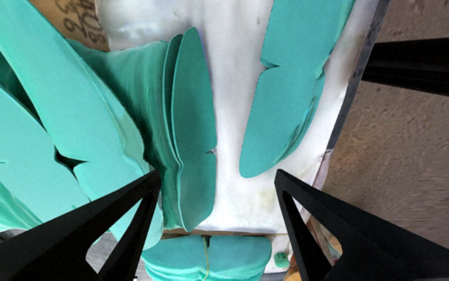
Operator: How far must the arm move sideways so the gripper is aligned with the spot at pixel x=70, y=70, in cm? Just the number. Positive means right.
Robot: -10.1
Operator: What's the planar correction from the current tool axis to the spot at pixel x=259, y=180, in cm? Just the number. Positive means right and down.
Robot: 5.9, 8.5
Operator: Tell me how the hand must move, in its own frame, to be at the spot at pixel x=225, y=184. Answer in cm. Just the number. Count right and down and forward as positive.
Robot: 0.8, 9.5, 8.5
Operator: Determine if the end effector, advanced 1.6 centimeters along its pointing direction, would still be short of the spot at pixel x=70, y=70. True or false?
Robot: True.
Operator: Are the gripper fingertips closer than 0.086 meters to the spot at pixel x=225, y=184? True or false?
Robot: False.
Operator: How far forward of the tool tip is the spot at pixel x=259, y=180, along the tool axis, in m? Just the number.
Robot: 0.082
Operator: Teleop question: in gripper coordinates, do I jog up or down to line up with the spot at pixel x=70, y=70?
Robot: up
